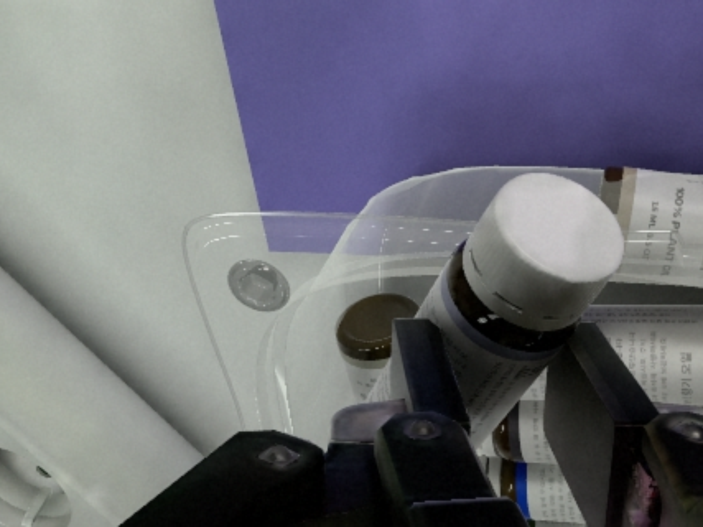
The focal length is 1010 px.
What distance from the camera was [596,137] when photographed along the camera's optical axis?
22.9cm

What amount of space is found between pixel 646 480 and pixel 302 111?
14.0cm

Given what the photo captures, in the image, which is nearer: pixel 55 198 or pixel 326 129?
pixel 326 129

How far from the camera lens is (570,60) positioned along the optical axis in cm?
22.0

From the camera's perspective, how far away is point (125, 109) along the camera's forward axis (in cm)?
26.1

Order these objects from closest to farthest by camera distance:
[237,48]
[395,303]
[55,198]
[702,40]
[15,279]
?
[702,40] → [237,48] → [395,303] → [55,198] → [15,279]

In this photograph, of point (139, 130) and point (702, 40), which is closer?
point (702, 40)

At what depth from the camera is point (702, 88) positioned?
0.22 m

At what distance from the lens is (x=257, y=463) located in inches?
4.70

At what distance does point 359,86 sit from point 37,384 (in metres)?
0.14

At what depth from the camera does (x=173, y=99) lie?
25.5 cm

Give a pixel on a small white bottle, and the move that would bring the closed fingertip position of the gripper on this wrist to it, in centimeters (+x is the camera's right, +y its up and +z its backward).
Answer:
(491, 285), offset (-0.3, 1.6, 2.2)

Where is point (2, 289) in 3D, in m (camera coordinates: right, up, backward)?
(-0.105, -0.008, -0.302)

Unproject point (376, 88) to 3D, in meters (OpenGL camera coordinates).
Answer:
(0.006, 0.041, -0.236)

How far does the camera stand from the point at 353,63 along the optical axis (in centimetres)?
23.4

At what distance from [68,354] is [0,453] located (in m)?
0.04

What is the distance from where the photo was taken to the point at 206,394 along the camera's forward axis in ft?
1.04

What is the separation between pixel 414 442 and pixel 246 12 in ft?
0.45
